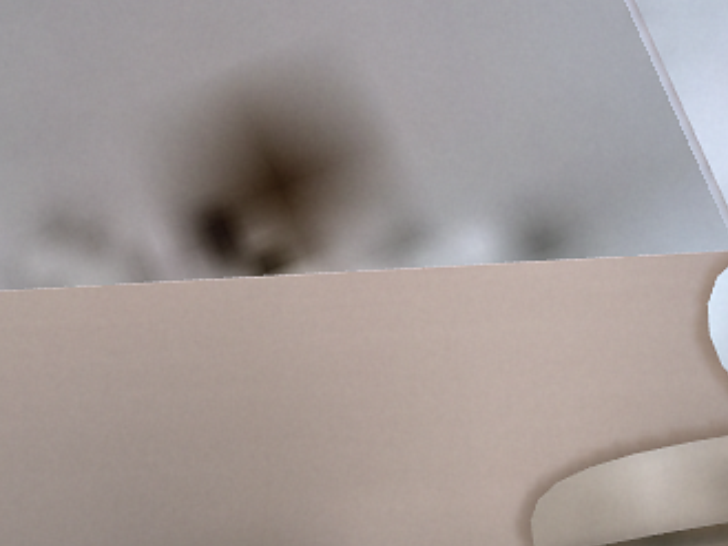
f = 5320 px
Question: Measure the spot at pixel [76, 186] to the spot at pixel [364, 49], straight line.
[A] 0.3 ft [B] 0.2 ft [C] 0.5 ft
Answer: [C] 0.5 ft

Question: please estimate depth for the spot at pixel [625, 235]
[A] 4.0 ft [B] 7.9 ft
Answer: [B] 7.9 ft

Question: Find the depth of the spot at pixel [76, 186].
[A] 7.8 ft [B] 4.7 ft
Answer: [A] 7.8 ft

